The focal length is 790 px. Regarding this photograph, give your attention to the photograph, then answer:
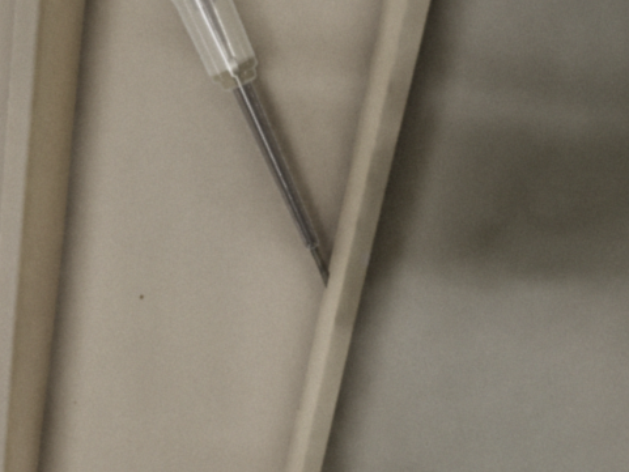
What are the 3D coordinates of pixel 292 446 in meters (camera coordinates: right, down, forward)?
(-0.007, 0.066, 0.243)

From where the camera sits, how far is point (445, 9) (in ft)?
0.710

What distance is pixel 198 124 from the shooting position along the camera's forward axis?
0.718ft

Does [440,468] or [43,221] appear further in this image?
[440,468]

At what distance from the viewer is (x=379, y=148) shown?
0.199m

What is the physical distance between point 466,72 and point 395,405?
103 millimetres

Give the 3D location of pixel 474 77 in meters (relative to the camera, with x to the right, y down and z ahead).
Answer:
(0.044, -0.044, 0.222)

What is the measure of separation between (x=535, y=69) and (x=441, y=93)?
0.026m

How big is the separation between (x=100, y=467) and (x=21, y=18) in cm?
13.9

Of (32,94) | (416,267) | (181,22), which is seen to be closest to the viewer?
(32,94)

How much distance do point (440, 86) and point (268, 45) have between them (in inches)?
1.93

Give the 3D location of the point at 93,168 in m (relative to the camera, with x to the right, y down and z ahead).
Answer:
(-0.063, -0.019, 0.220)

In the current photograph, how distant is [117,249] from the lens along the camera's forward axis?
227 mm

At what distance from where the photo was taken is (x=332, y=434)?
9.79 inches

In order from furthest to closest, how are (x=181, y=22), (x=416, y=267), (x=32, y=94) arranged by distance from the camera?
(x=416, y=267)
(x=181, y=22)
(x=32, y=94)

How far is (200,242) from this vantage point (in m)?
0.228

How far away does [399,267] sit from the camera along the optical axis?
0.772ft

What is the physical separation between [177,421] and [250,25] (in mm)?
122

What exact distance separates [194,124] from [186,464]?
10.8 cm

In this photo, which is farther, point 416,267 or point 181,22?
point 416,267

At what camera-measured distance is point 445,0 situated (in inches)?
8.50

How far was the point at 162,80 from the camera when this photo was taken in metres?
0.215

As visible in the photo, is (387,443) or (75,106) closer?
(75,106)
